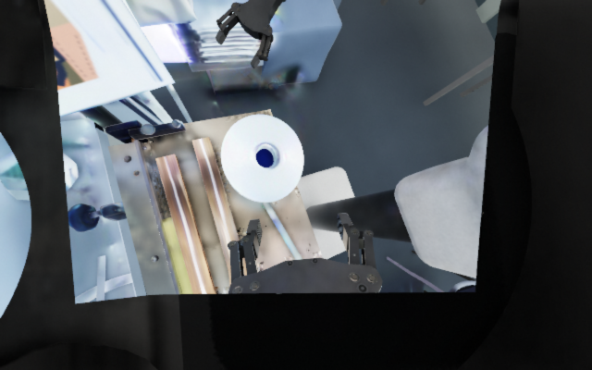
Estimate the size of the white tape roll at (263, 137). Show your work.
Physical size ~ 15.6 cm
Edges: (262, 114), (262, 202)
Size in the image = 202 - 114 = 88 px
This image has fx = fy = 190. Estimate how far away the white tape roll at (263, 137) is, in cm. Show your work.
Distance from the camera = focal length * physical size / size in the image = 190 * 15.6 / 88 = 33.7 cm
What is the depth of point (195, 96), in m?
1.256
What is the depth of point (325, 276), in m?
0.115
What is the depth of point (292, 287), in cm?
11.0
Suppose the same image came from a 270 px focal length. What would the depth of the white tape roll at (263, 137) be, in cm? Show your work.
Distance from the camera = focal length * physical size / size in the image = 270 * 15.6 / 88 = 47.9 cm
